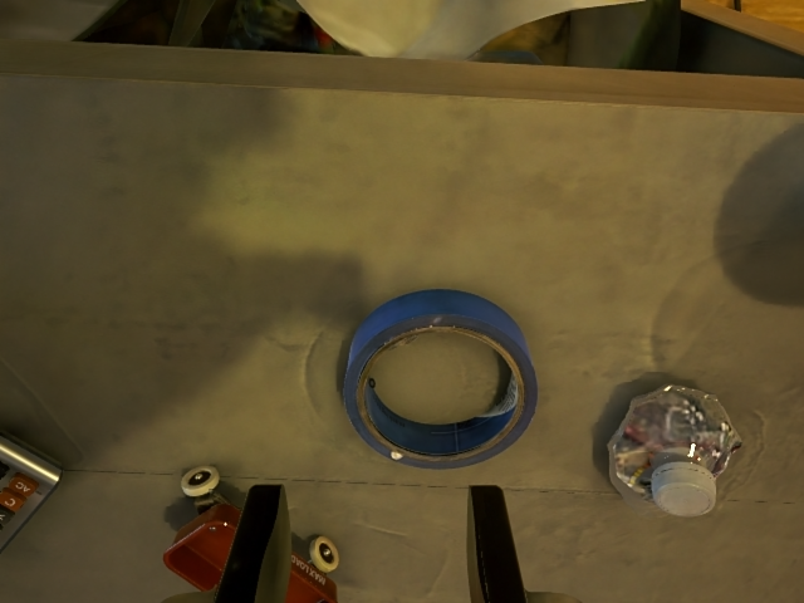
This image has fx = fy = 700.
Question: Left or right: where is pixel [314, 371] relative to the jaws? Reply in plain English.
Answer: To grasp pixel [314, 371], the jaws have to slide left.

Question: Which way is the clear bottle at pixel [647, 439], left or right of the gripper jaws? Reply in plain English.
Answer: The clear bottle at pixel [647, 439] lies to the gripper's right.

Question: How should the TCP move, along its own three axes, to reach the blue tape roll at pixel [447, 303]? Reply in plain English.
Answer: The fingertips will meet the blue tape roll at pixel [447, 303] after a gripper-frame move of 2.7 centimetres to the right, 3.2 centimetres down and 18.2 centimetres forward.

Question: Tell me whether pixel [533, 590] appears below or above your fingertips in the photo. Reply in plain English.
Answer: In the photo, pixel [533, 590] is below the fingertips.

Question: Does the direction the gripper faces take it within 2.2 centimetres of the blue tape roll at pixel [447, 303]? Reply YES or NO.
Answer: NO

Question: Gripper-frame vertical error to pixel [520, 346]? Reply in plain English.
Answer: The up/down offset of pixel [520, 346] from the tool axis, in gripper coordinates, is 5.1 centimetres down.

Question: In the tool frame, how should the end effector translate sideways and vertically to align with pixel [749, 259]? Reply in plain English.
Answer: Aligning the claw with pixel [749, 259] in gripper coordinates takes 17.0 centimetres to the right and 1.5 centimetres down.

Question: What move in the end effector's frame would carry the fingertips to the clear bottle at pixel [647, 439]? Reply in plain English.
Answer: Using the gripper's own axes, the move from the fingertips to the clear bottle at pixel [647, 439] is 12.7 centimetres to the right, 10.2 centimetres down and 17.2 centimetres forward.

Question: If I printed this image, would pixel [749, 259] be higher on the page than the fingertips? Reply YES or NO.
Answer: YES.

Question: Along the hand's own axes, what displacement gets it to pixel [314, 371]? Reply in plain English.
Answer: The TCP reaches pixel [314, 371] after a tool-frame translation of 4.1 centimetres to the left, 8.0 centimetres down and 20.3 centimetres forward.

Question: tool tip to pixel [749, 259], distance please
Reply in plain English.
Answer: The separation between the fingertips and pixel [749, 259] measures 25.8 centimetres.

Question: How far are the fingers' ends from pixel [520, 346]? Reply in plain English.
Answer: Straight-line range from the fingertips to pixel [520, 346]: 19.1 centimetres.

